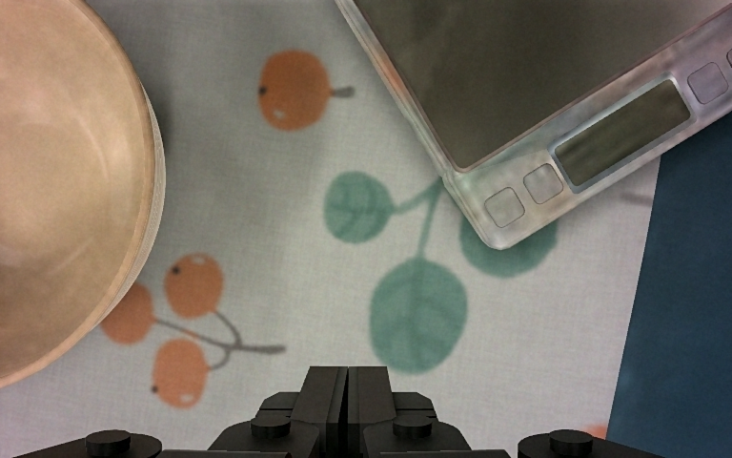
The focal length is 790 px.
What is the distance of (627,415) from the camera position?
245 millimetres

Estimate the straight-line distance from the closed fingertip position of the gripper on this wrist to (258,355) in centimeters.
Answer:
12.4

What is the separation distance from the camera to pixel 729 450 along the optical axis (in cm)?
24.3

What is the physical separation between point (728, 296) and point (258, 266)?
0.483 feet

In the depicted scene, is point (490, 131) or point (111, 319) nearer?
point (490, 131)

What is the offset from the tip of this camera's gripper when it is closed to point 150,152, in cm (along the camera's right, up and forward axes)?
(-5.2, 5.4, 6.6)

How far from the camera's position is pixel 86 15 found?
205 millimetres

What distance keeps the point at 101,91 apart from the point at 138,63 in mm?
21

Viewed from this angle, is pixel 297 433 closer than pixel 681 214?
Yes

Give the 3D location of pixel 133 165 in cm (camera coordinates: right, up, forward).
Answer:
(-7.3, 2.0, 24.8)

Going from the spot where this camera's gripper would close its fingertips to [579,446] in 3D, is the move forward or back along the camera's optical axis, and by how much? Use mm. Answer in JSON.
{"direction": "back", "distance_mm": 46}

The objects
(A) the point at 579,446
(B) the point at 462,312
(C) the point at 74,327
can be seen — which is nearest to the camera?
(A) the point at 579,446

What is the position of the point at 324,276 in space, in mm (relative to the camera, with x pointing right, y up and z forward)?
(-13, -15, 255)

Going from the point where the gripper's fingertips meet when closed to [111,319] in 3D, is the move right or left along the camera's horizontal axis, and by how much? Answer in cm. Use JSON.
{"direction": "left", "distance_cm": 8.0}

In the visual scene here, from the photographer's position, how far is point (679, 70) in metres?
0.237

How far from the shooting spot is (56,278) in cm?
25.3

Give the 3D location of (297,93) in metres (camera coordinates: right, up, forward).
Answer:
(-0.022, 0.044, 0.258)

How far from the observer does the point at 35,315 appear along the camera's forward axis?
245mm

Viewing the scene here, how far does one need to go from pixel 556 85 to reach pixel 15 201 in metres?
0.175

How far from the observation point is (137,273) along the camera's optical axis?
0.725ft

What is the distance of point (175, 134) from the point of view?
261 millimetres

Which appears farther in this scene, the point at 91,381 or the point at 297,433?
the point at 91,381

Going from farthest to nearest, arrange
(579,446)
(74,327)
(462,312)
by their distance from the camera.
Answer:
(462,312) > (74,327) > (579,446)

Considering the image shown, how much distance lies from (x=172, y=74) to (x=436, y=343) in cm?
12.3

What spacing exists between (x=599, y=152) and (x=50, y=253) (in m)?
0.175

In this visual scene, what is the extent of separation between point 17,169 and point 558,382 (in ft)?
0.612

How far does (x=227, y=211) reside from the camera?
25.8 cm
